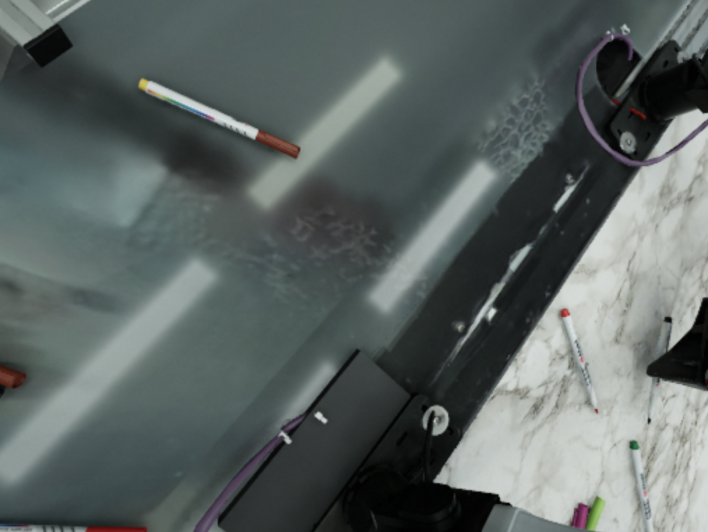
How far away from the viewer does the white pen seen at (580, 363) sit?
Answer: around 19.6 inches
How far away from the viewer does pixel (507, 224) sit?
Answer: around 18.9 inches
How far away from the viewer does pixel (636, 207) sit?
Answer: around 21.4 inches
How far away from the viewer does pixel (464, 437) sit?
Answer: around 18.2 inches
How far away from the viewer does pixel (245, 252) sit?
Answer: around 15.8 inches
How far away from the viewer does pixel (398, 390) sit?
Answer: around 16.8 inches
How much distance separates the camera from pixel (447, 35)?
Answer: around 18.3 inches
